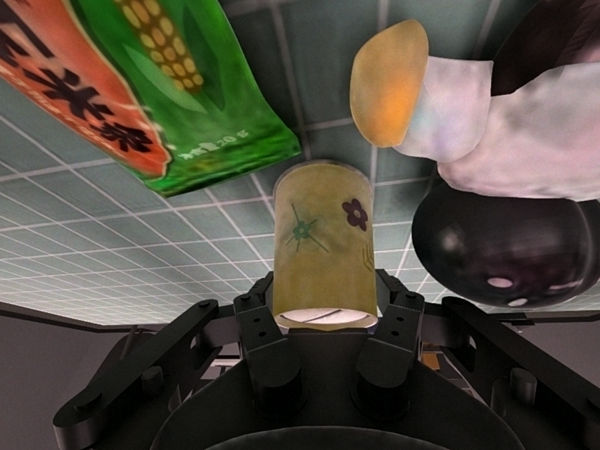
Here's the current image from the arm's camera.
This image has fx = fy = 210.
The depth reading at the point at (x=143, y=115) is 0.09 metres.
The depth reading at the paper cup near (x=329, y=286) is 0.09 metres.
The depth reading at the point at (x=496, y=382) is 0.06 metres.
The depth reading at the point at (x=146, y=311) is 0.45 metres.
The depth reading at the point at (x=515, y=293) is 0.08 metres.
